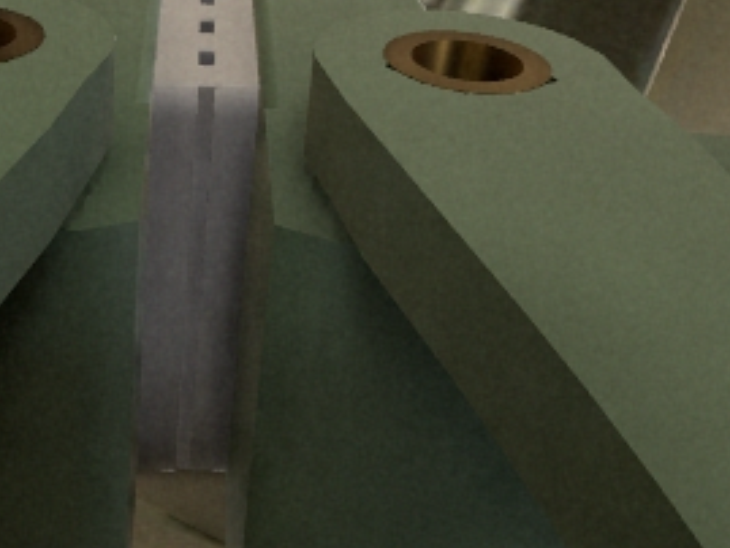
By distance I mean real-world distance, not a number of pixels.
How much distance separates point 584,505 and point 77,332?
21mm

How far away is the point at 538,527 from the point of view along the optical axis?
0.170ft

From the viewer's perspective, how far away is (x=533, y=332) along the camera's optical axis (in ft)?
0.107

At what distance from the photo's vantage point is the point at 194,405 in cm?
6.5

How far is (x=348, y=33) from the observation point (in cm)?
4.9

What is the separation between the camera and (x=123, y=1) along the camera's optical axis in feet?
0.206

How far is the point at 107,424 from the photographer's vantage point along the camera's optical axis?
0.157 feet

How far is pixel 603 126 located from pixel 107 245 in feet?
0.055

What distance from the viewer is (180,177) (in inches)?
2.31

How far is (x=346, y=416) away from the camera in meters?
0.048

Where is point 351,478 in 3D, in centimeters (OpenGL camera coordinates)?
(-0.1, -0.8, -5.0)

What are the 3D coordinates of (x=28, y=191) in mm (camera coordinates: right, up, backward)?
(-10, 2, -38)

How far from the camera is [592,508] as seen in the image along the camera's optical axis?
1.19 inches

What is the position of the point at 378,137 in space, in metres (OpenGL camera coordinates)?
(0.000, 0.004, -0.041)
